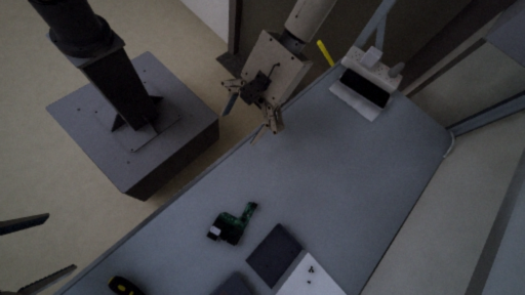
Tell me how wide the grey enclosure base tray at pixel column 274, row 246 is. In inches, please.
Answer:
3.8 inches.
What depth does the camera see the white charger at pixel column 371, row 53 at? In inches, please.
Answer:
23.4 inches.
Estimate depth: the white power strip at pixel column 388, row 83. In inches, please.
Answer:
24.5 inches.
